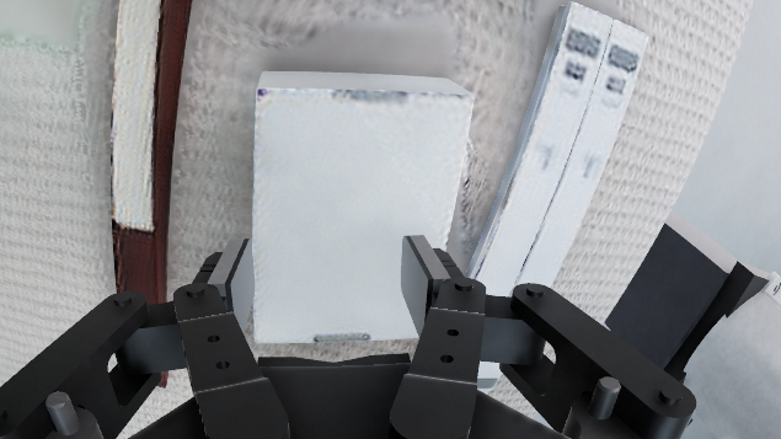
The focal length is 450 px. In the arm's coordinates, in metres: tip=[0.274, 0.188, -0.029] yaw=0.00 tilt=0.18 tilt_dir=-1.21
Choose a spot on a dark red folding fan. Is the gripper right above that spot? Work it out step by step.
Dark red folding fan: at (149, 110)
Where the gripper would land: (318, 204)
Gap right in the picture ~ -0.075 m
Gap up in the picture ~ 0.041 m
Picture right, in the arm's axes = (cos(yaw), sin(yaw)) = (cos(0.00), sin(0.00)) = (1.000, 0.000)
Picture up, in the arm's axes = (-sin(yaw), cos(yaw)) = (0.000, 1.000)
Move = gap right * picture right + gap up * picture up = -0.075 * (1.000, 0.000) + 0.041 * (0.000, 1.000) = (-0.075, 0.041) m
Goal = tip + move = (0.274, 0.188) + (-0.075, 0.041) = (0.199, 0.229) m
Distance to move = sqrt((-0.075)**2 + 0.041**2) = 0.085 m
Lined up (within 0.02 m)? 0.085 >= 0.02, so no
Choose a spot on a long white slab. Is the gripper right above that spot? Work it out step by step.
Long white slab: at (606, 53)
Where the gripper would land: (318, 204)
Gap right in the picture ~ 0.155 m
Gap up in the picture ~ 0.068 m
Picture right, in the arm's axes = (cos(yaw), sin(yaw)) = (cos(0.00), sin(0.00)) = (1.000, 0.000)
Picture up, in the arm's axes = (-sin(yaw), cos(yaw)) = (0.000, 1.000)
Move = gap right * picture right + gap up * picture up = 0.155 * (1.000, 0.000) + 0.068 * (0.000, 1.000) = (0.155, 0.068) m
Goal = tip + move = (0.274, 0.188) + (0.155, 0.068) = (0.429, 0.256) m
Distance to move = sqrt(0.155**2 + 0.068**2) = 0.169 m
Lined up (within 0.02 m)? 0.169 >= 0.02, so no
